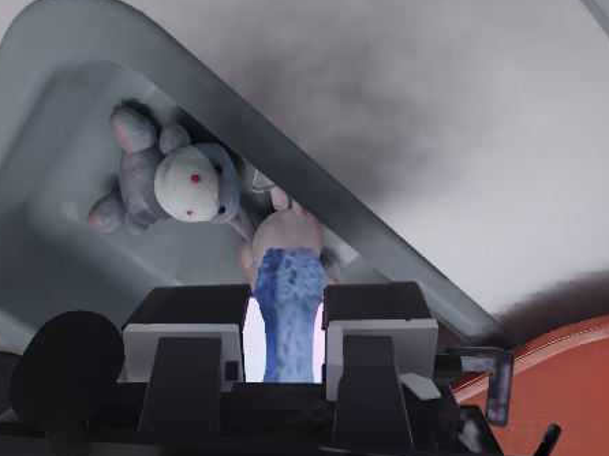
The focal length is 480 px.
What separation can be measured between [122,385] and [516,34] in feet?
0.44

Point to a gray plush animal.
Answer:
[157, 182]

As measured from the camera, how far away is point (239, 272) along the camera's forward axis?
0.907ft

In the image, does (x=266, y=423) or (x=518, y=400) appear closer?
(x=266, y=423)

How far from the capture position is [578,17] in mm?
129

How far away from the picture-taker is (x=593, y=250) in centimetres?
17.0

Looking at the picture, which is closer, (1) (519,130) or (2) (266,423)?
(2) (266,423)

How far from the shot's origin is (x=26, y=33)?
14.7cm

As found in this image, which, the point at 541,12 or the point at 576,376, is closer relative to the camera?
the point at 541,12

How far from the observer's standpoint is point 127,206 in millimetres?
226

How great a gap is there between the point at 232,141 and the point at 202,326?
7.0cm

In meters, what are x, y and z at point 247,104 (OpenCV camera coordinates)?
(-0.018, -0.040, 0.154)

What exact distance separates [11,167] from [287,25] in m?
0.13

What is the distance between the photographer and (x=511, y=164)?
0.510ft

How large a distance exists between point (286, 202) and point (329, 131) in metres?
0.08

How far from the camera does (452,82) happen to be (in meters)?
0.14

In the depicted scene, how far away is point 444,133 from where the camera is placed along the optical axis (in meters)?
0.15

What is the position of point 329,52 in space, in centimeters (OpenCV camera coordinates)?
(0.8, -5.3, 14.2)
